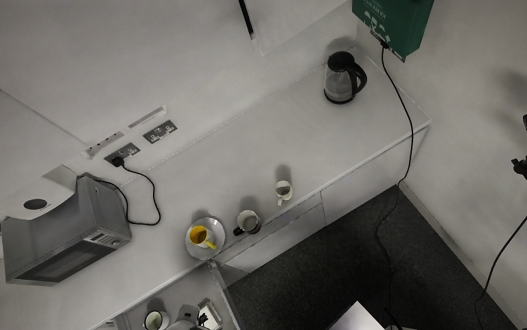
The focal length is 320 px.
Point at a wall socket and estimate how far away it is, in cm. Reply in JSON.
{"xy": [127, 150], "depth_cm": 148.8}
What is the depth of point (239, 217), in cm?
137.5
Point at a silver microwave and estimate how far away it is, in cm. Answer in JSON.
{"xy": [55, 241], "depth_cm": 132.0}
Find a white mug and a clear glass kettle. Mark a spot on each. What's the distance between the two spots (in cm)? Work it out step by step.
White mug: pixel (155, 320), depth: about 154.5 cm
Clear glass kettle: pixel (338, 89), depth: about 148.7 cm
Difference across the image: about 141.5 cm
Depth difference = 154.5 - 148.7 = 5.8 cm
Distance = sqrt(difference across the image^2 + depth difference^2) = sqrt(141.5^2 + 5.8^2) = 141.6 cm
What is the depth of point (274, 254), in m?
2.024
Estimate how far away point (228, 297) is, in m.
1.487
